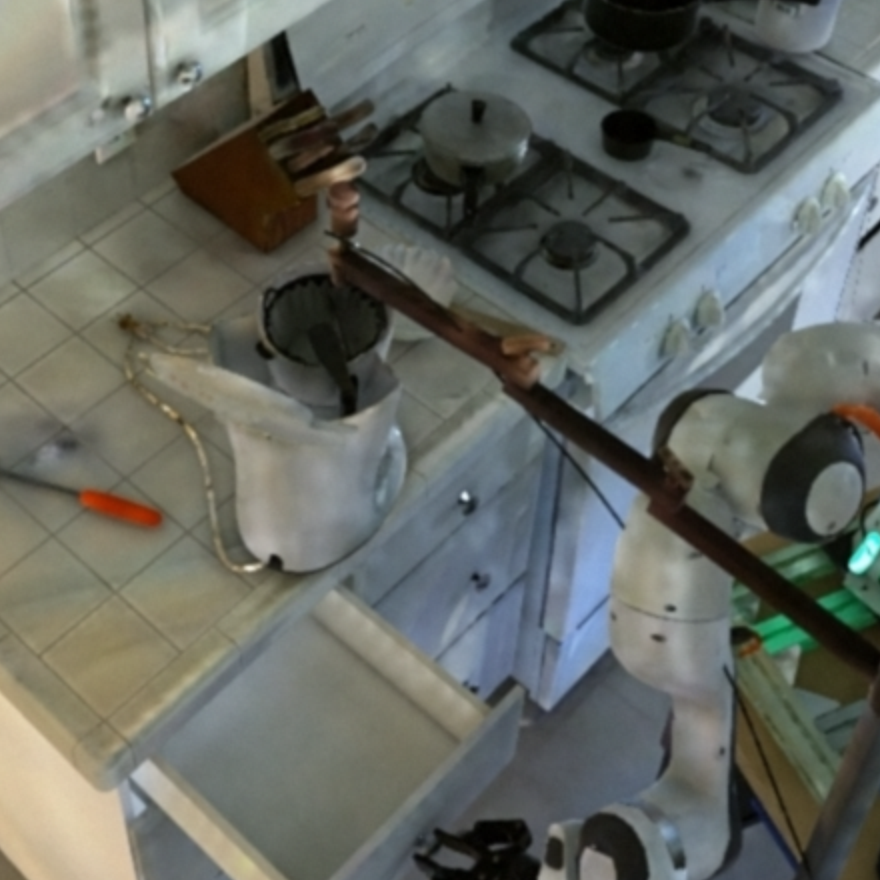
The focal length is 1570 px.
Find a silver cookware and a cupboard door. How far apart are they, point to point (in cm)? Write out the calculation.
Silver cookware: at (487, 137), depth ~ 221.0 cm
Cupboard door: at (3, 9), depth ~ 143.2 cm
Offset in the image plane ~ 52.5 cm
Depth offset = 221.0 - 143.2 = 77.8 cm
Distance = sqrt(offset in the image plane**2 + depth offset**2) = sqrt(52.5**2 + 77.8**2) = 93.9 cm
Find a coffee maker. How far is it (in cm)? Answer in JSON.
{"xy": [337, 497], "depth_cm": 171.3}
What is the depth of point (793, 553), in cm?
187.7
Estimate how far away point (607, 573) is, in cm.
246.6
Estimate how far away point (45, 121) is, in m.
1.562
